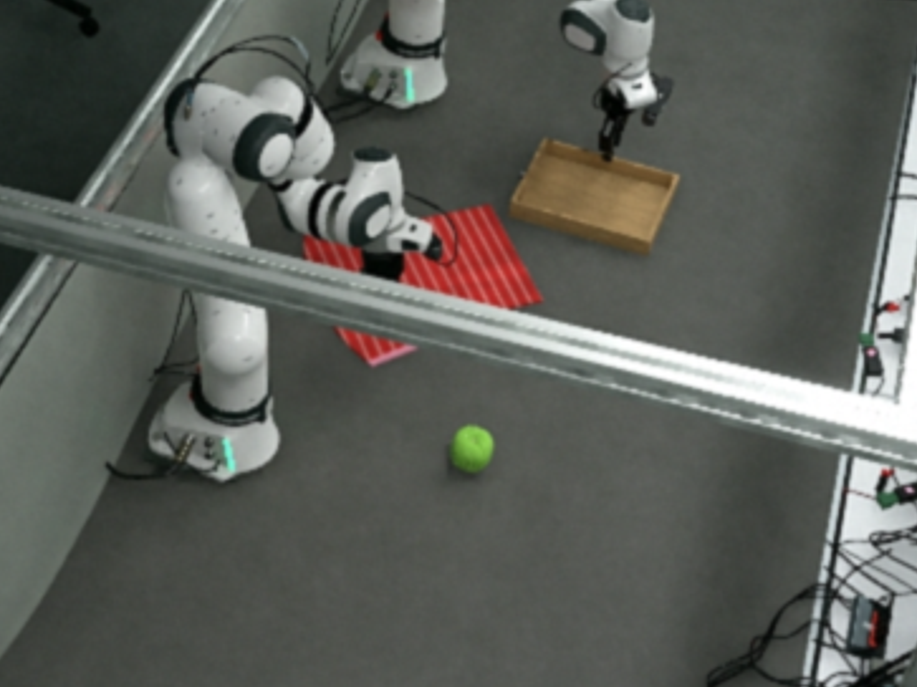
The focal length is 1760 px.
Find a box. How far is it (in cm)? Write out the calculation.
Location: (559, 203)
Edge pixels: (520, 174), (664, 216)
Size in pixels = sqrt((664 - 520)^2 + (216 - 174)^2) = 150 px
True size: about 29.8 cm
Depth = focal length * true size / size in pixels = 1760 * 29.8 / 150 = 349.7 cm
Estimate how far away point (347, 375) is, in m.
3.186
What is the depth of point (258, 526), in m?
2.944
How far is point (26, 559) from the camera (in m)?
2.765
